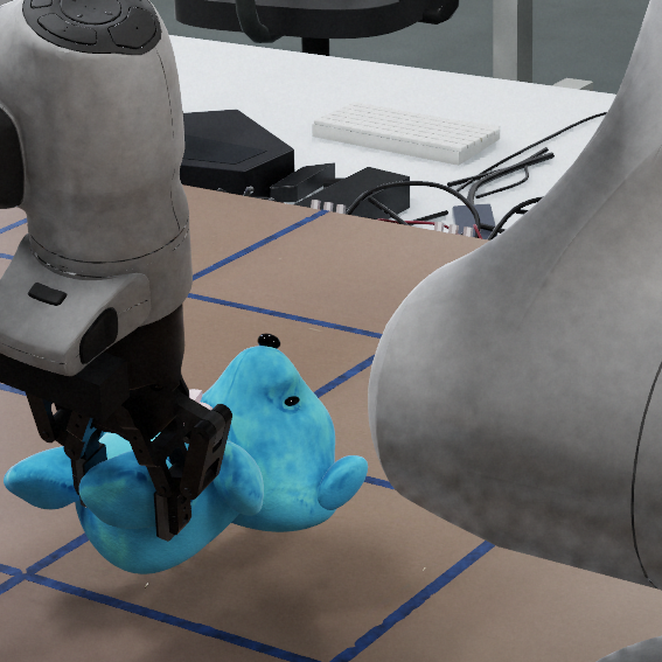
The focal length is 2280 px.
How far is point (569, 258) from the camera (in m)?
0.788
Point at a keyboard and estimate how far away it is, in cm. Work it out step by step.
Location: (380, 127)
Edge pixels: (317, 118), (487, 147)
Apparent size = √((487 - 317)² + (147 - 118)²) = 172 px
Physical size ≈ 20.8 cm
Depth = focal length × physical size / apparent size = 2280 × 20.8 / 172 = 275.7 cm
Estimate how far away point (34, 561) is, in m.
1.527
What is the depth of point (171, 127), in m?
1.182
